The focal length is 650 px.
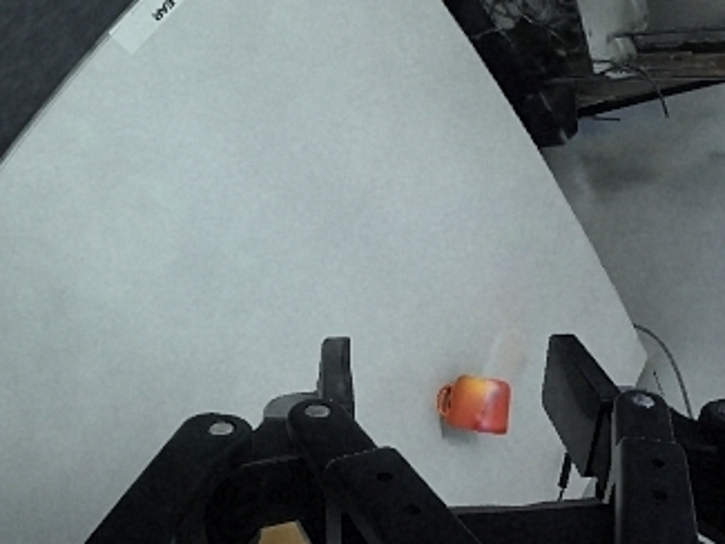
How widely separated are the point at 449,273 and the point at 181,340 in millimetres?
248

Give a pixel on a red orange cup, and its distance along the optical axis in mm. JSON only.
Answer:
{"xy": [469, 391], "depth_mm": 546}

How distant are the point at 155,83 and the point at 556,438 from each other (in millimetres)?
584

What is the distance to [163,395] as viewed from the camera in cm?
39.5

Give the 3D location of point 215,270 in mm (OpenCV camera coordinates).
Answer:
(-95, -1, 410)

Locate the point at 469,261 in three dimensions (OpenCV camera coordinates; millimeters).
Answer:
(95, -9, 569)

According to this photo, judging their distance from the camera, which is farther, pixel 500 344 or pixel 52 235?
pixel 500 344

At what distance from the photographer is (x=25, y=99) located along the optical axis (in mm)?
991

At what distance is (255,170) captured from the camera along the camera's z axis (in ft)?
1.375

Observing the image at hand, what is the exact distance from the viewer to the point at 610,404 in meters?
0.130

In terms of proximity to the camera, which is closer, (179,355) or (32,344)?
(32,344)

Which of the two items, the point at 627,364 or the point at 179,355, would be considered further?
the point at 627,364

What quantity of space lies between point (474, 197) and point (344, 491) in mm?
490

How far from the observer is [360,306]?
493 mm

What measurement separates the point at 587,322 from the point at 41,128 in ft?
2.001

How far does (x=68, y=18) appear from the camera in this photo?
101.5 centimetres

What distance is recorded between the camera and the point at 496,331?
1.995 ft

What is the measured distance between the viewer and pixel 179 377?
40.2 cm
